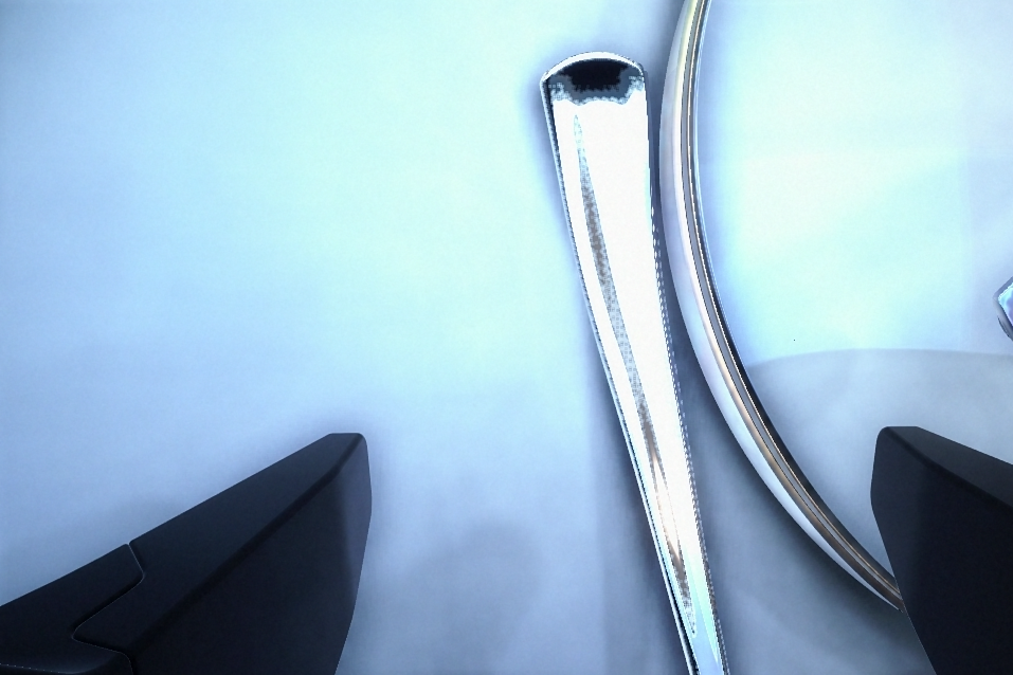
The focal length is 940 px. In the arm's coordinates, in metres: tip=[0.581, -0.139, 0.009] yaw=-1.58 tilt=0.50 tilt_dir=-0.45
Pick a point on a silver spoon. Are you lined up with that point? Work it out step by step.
Silver spoon: at (577, 102)
Going straight down, the gripper lands at: (560, 461)
Gap right in the picture ≈ 0.002 m
Gap up in the picture ≈ 0.053 m
Picture right, in the arm's axes = (cos(yaw), sin(yaw)) = (cos(-1.58), sin(-1.58)) = (-0.009, -1.000)
Picture up, in the arm's axes = (-sin(yaw), cos(yaw)) = (1.000, -0.009)
Move = gap right × picture right + gap up × picture up = 0.002 × (-0.009, -1.000) + 0.053 × (1.000, -0.009) = (0.053, -0.002) m
Target = tip + move = (0.581, -0.139) + (0.053, -0.002) = (0.634, -0.141) m
Length of the move = √(0.053² + (-0.002)²) = 0.053 m
Lined up (within 0.02 m)? 0.053 ≥ 0.02, so no
